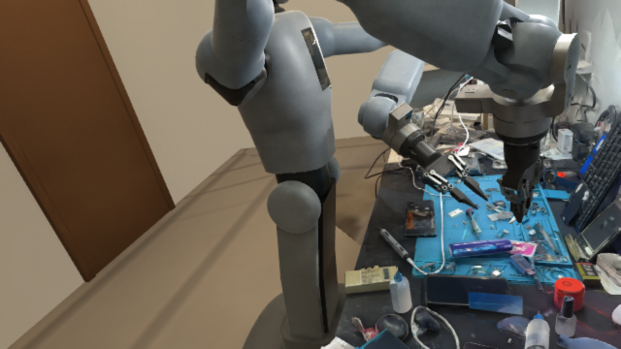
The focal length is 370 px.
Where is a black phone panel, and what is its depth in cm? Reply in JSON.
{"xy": [592, 245], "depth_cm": 72.0}
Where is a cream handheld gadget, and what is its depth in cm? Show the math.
Location: (380, 279)
Edges: (370, 267), (372, 290)
Size in pixels = sqrt((372 - 370)^2 + (290 - 267)^2) = 23 px
True size ≈ 5.1 cm
Distance = focal length * true size / size in pixels = 370 * 5.1 / 23 = 82.0 cm
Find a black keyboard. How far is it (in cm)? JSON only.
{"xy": [600, 174], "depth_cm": 77.0}
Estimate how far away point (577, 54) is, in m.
0.436
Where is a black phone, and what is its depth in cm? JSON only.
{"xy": [444, 296], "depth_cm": 70.2}
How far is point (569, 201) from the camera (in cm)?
86.8
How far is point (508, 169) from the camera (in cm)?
57.0
